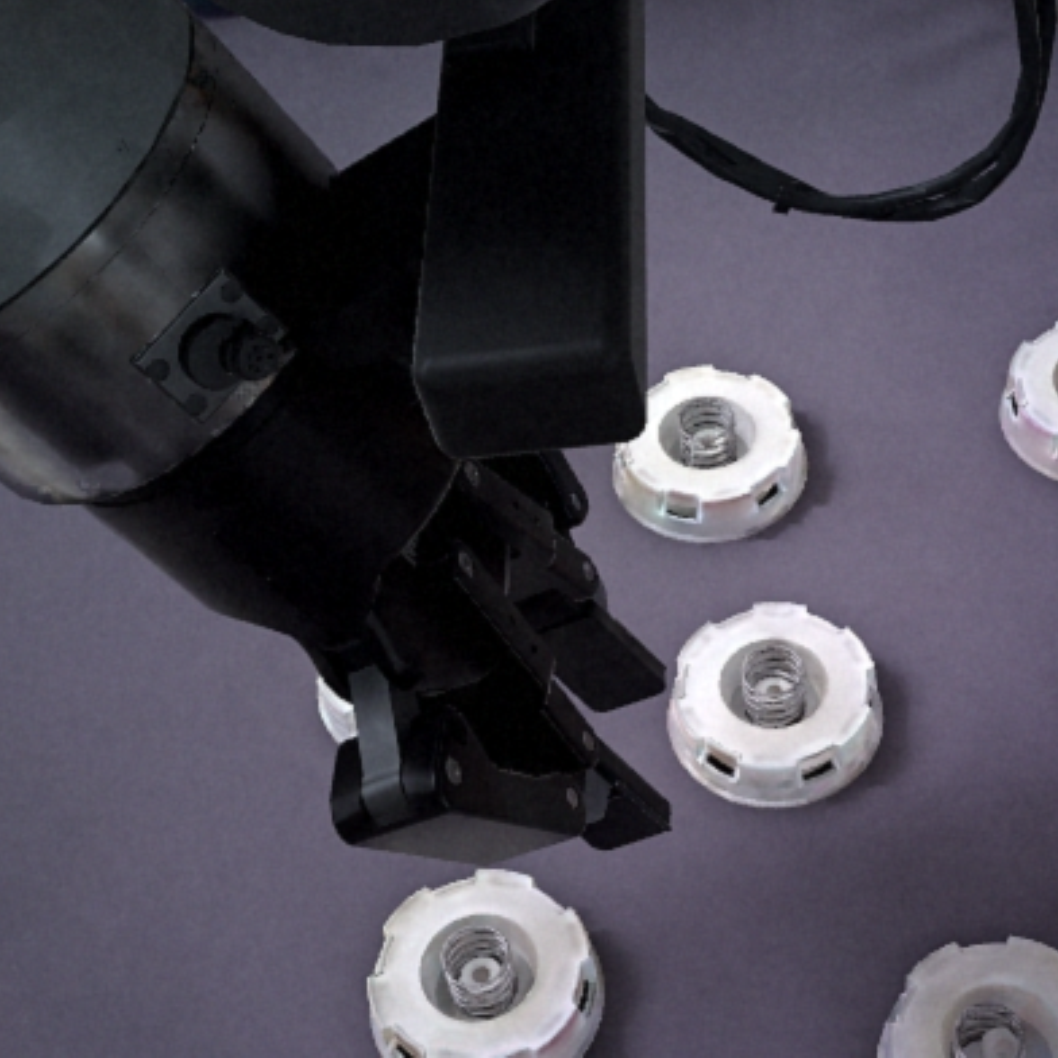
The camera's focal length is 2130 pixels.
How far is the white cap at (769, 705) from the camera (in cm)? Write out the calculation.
True size ≈ 6.5 cm
Opposite edges: (669, 705), (882, 705)
Apparent size = 882 - 669 = 213 px
Distance = focal length * true size / apparent size = 2130 * 6.5 / 213 = 65.0 cm
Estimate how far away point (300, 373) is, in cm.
39.3
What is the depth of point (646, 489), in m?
0.692
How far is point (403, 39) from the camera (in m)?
0.300
